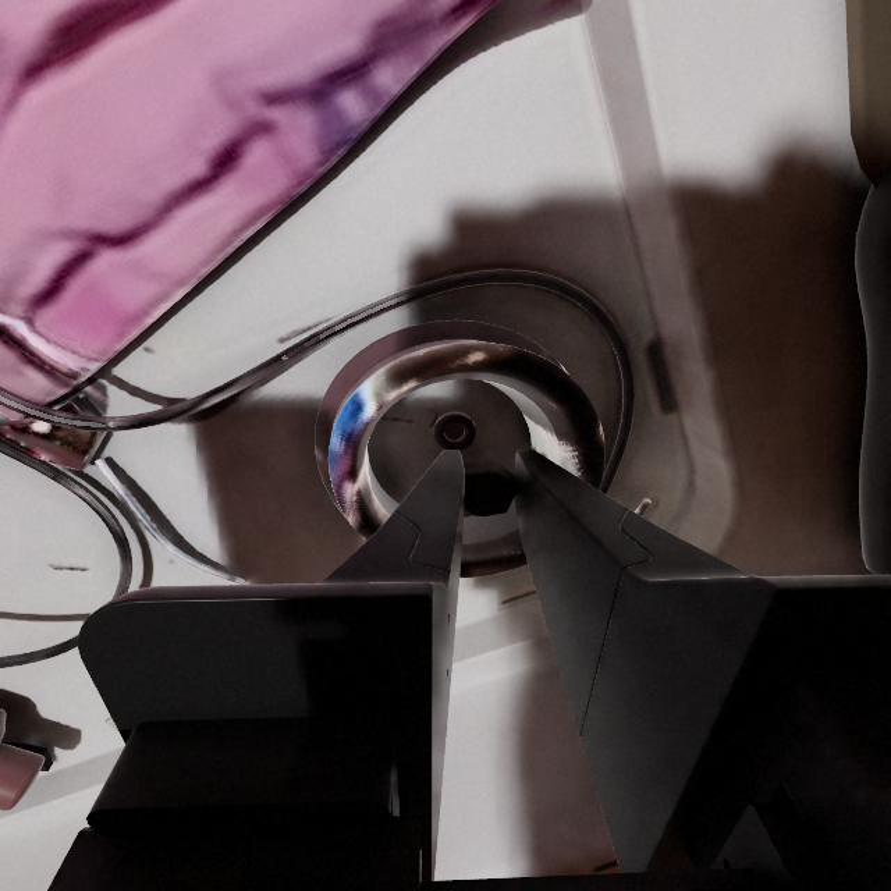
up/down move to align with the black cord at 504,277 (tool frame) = up by 4.1 cm
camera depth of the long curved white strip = 13.3 cm
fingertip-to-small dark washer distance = 2.1 cm
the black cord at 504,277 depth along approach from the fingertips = 1.9 cm
